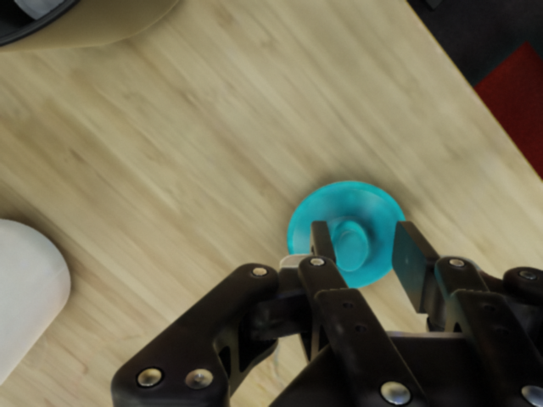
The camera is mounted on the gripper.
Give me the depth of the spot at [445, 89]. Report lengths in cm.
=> Around 17.4 centimetres.
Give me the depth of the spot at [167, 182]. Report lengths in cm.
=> Around 19.4 centimetres.
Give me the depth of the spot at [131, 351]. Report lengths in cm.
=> Around 23.0 centimetres.
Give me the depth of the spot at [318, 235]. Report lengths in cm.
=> Around 15.2 centimetres.
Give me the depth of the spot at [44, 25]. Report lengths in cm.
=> Around 9.1 centimetres.
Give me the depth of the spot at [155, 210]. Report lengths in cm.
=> Around 19.9 centimetres.
